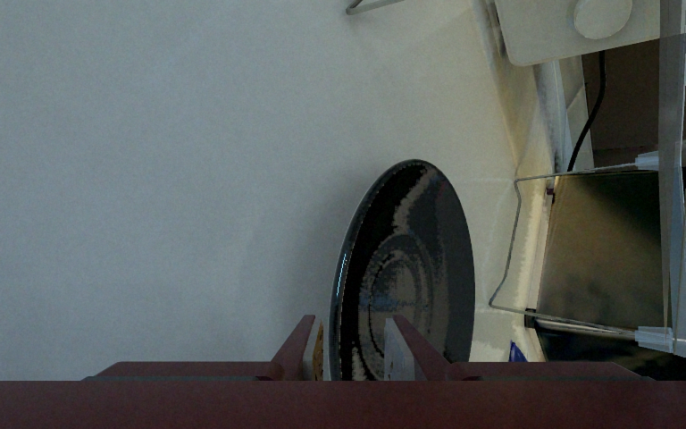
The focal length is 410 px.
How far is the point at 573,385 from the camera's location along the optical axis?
0.147ft

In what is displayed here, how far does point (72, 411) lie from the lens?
38 mm

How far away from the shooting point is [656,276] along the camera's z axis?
1.497ft

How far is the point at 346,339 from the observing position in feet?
0.568

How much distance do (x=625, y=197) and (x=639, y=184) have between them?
0.091 feet

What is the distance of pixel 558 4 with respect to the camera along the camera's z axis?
356 mm

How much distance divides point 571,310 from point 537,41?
0.296 m

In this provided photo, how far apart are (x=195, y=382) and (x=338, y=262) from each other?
4.44 inches

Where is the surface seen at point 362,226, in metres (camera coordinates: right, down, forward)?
(0.008, 0.005, 0.174)

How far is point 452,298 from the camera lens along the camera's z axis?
264mm

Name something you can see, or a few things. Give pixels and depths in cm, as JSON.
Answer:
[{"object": "black cord", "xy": [595, 108], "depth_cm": 67.6}, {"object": "clear plastic shelf", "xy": [673, 247], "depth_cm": 35.1}]

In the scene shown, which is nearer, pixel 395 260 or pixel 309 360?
pixel 309 360

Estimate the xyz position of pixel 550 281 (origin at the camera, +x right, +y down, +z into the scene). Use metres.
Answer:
(0.255, 0.082, 0.509)

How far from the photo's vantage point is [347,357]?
17.3cm

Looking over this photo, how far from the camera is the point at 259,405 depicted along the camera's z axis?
0.040 meters

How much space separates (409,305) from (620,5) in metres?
0.298

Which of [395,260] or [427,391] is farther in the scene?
[395,260]

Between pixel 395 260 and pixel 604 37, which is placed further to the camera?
pixel 604 37
